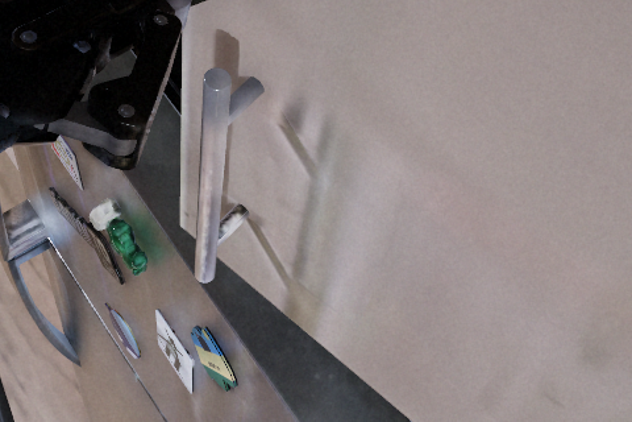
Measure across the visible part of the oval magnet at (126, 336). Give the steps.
True size ≈ 5.8 cm
Endpoints: (112, 308), (137, 358)
Size in pixels = sqrt((137 - 112)^2 + (358 - 308)^2) = 56 px
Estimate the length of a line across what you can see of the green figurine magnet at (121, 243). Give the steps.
True size ≈ 6.4 cm
Endpoints: (99, 203), (139, 275)
Size in pixels = sqrt((139 - 99)^2 + (275 - 203)^2) = 82 px
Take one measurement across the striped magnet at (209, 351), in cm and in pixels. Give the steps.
True size ≈ 5.7 cm
Endpoints: (195, 325), (230, 389)
Size in pixels = sqrt((230 - 195)^2 + (389 - 325)^2) = 73 px
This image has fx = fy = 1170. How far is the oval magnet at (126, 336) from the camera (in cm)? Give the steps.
Depth = focal length * true size / size in pixels = 1170 * 5.8 / 56 = 121.2 cm
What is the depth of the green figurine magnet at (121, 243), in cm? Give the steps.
Depth = focal length * true size / size in pixels = 1170 * 6.4 / 82 = 91.3 cm
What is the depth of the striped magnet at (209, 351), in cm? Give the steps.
Depth = focal length * true size / size in pixels = 1170 * 5.7 / 73 = 91.4 cm
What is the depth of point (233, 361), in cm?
81.8
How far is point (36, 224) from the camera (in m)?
1.325
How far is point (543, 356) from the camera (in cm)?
51.8
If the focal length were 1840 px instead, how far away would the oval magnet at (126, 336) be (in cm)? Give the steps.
Depth = focal length * true size / size in pixels = 1840 * 5.8 / 56 = 190.6 cm
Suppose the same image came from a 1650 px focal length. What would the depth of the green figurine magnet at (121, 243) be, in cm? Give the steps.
Depth = focal length * true size / size in pixels = 1650 * 6.4 / 82 = 128.8 cm
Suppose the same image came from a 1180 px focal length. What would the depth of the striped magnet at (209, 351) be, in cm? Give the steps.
Depth = focal length * true size / size in pixels = 1180 * 5.7 / 73 = 92.1 cm
